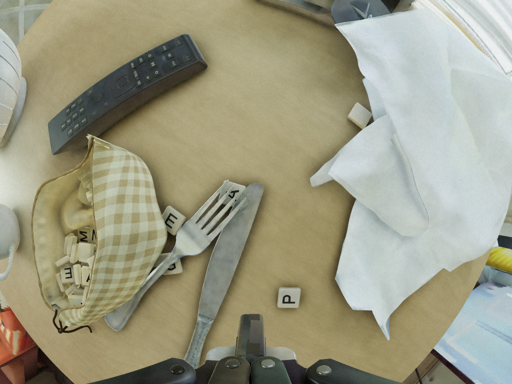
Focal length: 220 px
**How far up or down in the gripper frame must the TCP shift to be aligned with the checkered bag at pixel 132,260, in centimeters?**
Up by 2.3 centimeters.

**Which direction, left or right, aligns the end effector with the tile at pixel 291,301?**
Right.

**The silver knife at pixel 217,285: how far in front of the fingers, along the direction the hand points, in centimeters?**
6.9 centimeters.

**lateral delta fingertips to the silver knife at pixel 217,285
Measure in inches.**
Left by 1.2 inches.

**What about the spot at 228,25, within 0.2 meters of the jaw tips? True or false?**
False.

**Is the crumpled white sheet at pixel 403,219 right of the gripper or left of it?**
Right.

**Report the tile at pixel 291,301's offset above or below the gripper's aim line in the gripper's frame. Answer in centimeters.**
Down by 1.8 centimeters.

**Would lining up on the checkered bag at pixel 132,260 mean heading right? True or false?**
False.

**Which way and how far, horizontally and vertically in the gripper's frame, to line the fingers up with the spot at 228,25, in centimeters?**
Left by 2.6 centimeters, then up by 24.9 centimeters.

